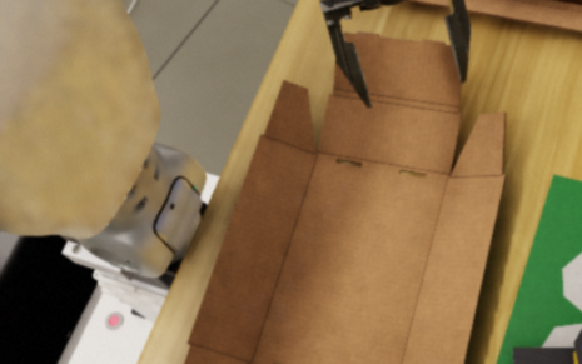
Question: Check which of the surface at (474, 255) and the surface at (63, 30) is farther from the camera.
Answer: the surface at (474, 255)

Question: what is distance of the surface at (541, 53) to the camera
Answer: 80.1 centimetres

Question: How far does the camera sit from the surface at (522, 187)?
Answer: 74.8 centimetres

